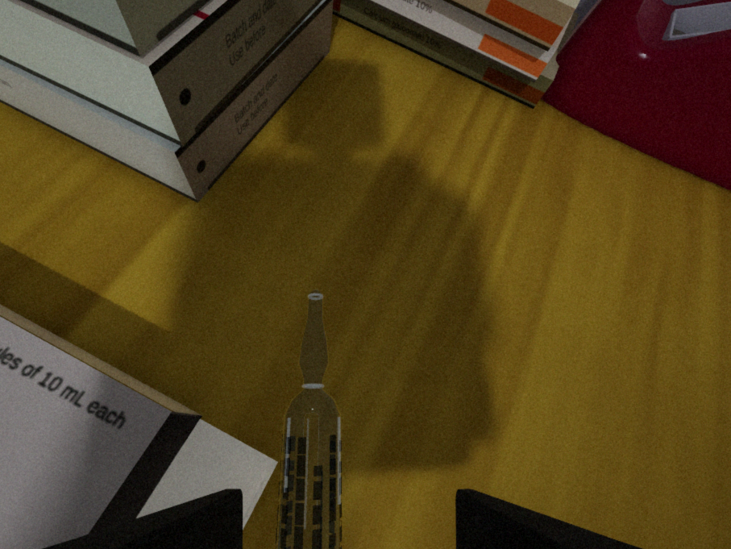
(1) What is the distance between the glass vial @ x=313, y=445 and the stacked box @ x=89, y=65, measured point to point? Round it.
Solution: 12 cm
(2) Let me know the depth of the stacked box @ x=89, y=65. Round it.
Solution: Somewhere near 9 cm.
(3) Report the depth value at point x=247, y=505. Round it.
Solution: Estimated at 9 cm.
(4) How much farther away does point x=460, y=68 sit than point x=149, y=91? Round it.
Solution: 9 cm more distance.
(5) Taking 20 cm as the threshold, is the glass vial @ x=313, y=445 beyond it from the camera? True or false?
Solution: false
(6) Depth difference? point x=495, y=12 vs. point x=157, y=451. Round it.
Solution: That's about 5 cm.
(7) i need the depth for point x=95, y=66
Round it.
Solution: It's roughly 9 cm from the lens.
(8) Determine the distance from point x=157, y=451 to point x=95, y=66. Round it.
Solution: Around 11 cm, point to point.
